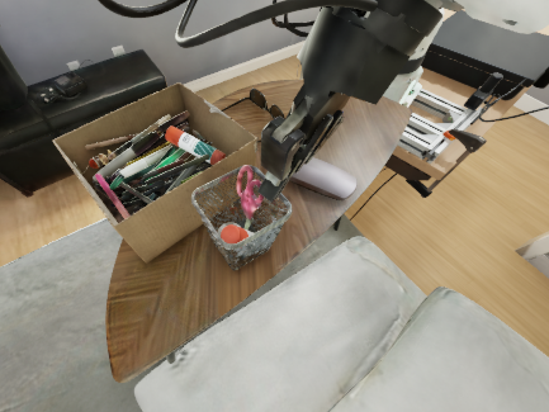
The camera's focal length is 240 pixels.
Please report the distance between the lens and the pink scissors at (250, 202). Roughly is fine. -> roughly 32 centimetres
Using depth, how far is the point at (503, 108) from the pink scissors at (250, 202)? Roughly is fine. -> roughly 109 centimetres
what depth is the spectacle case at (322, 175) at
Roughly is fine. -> roughly 47 centimetres
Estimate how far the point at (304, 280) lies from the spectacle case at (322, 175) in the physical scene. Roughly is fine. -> roughly 36 centimetres
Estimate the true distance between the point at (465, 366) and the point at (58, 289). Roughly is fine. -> roughly 116 centimetres
